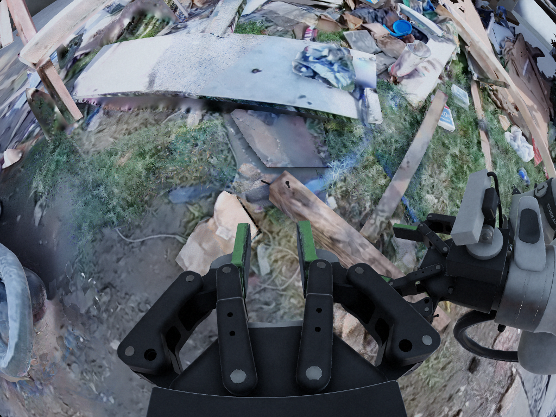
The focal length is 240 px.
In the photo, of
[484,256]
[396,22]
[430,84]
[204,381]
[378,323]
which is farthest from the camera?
[396,22]

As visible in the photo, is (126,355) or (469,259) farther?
(469,259)

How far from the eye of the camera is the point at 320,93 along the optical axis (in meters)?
0.415

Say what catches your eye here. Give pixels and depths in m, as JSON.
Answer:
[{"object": "long wooden plank", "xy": [427, 127], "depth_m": 0.420}, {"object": "long tan plank", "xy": [485, 50], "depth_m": 0.431}, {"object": "white painted board", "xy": [110, 70], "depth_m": 0.458}, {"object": "brown board scrap", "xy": [283, 138], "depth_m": 0.437}]

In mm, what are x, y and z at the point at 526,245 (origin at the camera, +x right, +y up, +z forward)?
(219, -32, 126)

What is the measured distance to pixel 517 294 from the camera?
4.76 inches

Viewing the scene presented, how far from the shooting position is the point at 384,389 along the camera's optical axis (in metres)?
0.033

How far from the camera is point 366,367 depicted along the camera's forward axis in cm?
7.0

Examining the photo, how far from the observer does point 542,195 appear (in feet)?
0.935

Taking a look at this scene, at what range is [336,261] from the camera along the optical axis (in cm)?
12.3

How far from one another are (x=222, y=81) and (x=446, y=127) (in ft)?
1.685

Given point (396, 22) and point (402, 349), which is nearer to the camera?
point (402, 349)

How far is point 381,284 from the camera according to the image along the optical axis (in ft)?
0.330

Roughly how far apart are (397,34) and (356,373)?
2.564ft

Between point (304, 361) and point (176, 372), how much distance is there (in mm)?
55

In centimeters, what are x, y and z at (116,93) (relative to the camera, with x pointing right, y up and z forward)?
(-38.3, 27.4, 42.9)

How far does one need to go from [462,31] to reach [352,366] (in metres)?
0.886

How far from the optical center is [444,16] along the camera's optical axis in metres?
0.429
